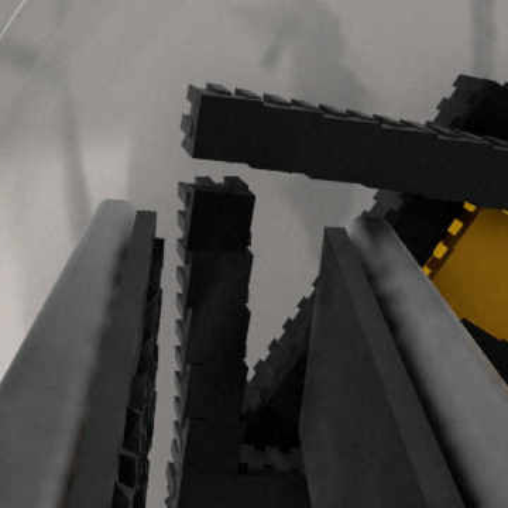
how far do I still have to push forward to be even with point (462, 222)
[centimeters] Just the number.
1.2
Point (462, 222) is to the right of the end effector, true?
Yep
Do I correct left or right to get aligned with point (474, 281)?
right
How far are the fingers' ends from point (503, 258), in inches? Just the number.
1.3
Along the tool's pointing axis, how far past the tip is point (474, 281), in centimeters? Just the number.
1.1
